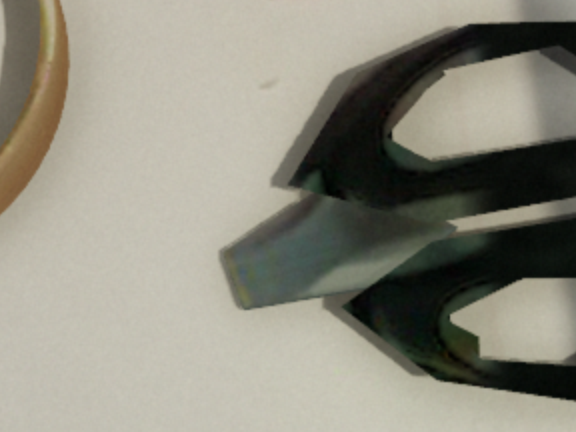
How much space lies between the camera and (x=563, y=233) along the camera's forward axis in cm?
32.5

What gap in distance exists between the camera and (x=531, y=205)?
0.33m

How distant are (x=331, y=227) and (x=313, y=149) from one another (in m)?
0.02

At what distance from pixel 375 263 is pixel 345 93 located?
0.04m

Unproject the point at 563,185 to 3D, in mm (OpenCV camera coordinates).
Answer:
(56, -6, 328)

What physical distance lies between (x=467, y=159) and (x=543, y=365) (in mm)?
45

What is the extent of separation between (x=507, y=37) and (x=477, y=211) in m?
0.04

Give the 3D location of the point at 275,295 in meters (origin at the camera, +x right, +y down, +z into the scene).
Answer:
(-0.003, 0.016, 0.329)

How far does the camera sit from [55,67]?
0.33m

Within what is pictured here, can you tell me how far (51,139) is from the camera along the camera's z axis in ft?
1.11

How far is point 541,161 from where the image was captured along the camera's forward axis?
0.33 metres

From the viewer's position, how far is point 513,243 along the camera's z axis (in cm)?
32.5

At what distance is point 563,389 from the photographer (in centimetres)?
31.8

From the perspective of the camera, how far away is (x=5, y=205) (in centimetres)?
33.4
